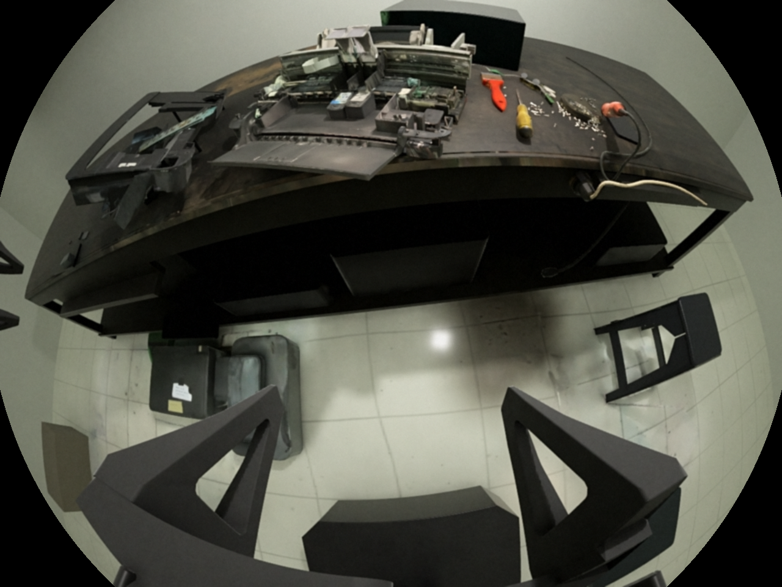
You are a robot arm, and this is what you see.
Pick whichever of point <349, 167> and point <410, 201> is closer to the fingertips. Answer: point <349, 167>
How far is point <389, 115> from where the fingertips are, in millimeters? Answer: about 392 mm
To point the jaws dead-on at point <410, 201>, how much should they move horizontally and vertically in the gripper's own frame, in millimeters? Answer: 30 mm to the right, then 50 mm up
